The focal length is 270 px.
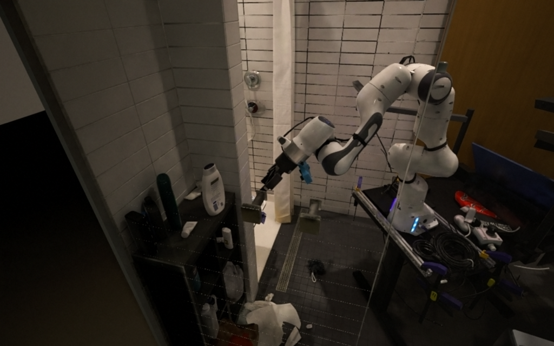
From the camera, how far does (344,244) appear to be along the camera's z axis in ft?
7.291

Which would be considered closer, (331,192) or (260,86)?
(260,86)

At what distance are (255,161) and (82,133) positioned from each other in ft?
5.921

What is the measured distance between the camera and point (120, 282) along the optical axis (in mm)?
2000

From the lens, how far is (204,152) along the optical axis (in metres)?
1.204

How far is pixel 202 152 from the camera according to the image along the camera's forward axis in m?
1.209

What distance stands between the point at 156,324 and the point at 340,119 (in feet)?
5.695

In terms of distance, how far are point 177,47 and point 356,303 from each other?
1788mm

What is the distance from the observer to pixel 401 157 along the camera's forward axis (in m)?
1.084

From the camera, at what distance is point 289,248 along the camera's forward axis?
2176 millimetres

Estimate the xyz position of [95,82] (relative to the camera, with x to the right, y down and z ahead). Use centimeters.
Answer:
(-50.2, -24.9, 74.4)

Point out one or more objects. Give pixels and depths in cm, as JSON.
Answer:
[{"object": "black bottle", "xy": [133, 217], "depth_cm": 88.4}, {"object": "tall dark green bottle", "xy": [163, 189], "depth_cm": 94.9}, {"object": "large white bottle", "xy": [215, 192], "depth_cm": 110.7}, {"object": "small dark bottle", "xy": [162, 233], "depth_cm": 100.1}]

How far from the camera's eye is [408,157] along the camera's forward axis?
3.517 feet

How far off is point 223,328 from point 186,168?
805 mm

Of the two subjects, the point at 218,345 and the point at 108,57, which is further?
the point at 218,345

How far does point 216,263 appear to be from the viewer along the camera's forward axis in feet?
3.966

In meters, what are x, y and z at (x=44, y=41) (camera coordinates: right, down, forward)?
(-0.528, -0.300, 0.612)

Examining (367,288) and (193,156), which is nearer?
(193,156)
